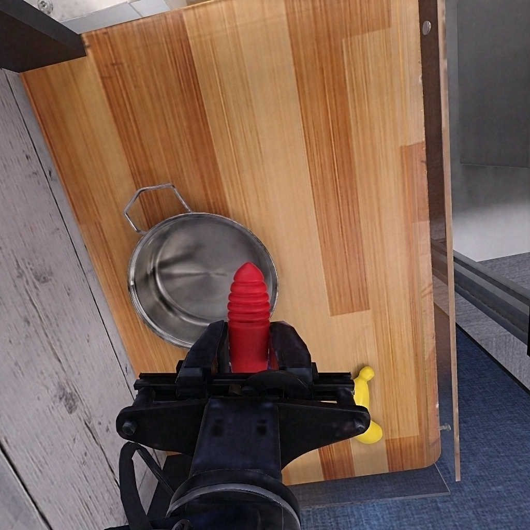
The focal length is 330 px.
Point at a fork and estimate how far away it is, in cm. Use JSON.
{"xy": [249, 295], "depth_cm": 17.6}
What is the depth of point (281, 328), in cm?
18.0
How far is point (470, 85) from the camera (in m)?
0.47
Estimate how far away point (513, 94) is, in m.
0.40
